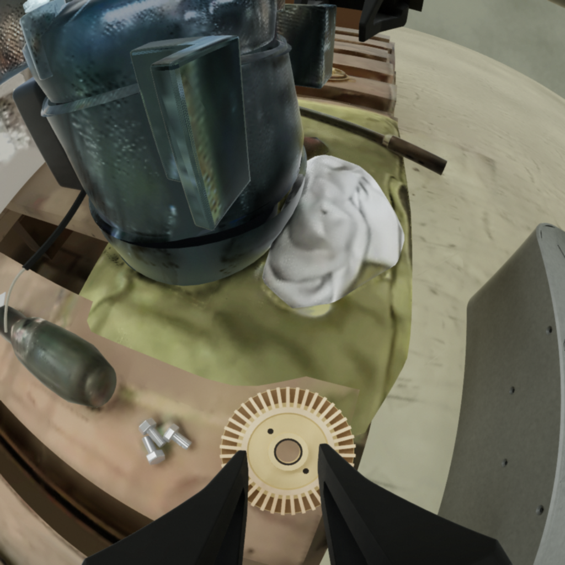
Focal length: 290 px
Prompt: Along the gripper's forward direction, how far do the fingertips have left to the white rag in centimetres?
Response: 5.9 centimetres.

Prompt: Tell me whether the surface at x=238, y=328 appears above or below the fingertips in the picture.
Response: Above.

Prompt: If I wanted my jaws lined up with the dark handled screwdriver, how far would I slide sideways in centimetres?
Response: 10.8 centimetres to the left.

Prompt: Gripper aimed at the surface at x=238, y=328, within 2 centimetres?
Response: No.

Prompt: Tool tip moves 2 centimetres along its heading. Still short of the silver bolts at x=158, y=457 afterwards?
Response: No.

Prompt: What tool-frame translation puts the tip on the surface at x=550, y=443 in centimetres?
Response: 23.0 centimetres to the right / 7.7 centimetres down / 2.9 centimetres forward.

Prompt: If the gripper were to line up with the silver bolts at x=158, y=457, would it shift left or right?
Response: Left.

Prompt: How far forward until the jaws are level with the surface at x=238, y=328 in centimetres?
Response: 5.7 centimetres.

